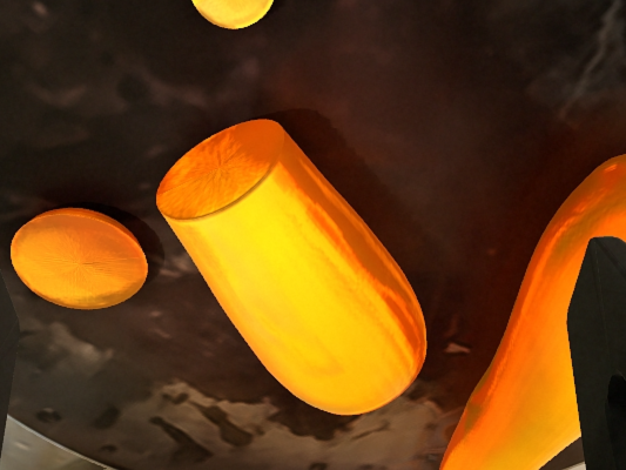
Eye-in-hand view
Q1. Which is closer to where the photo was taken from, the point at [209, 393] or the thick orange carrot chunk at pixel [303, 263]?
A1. the thick orange carrot chunk at pixel [303, 263]

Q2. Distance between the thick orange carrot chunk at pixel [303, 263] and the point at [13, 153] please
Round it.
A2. approx. 10cm

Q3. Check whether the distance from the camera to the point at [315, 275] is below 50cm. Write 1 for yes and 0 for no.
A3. 1

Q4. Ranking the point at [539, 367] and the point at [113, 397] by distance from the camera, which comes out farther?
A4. the point at [113, 397]

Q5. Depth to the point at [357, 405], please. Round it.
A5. approx. 27cm

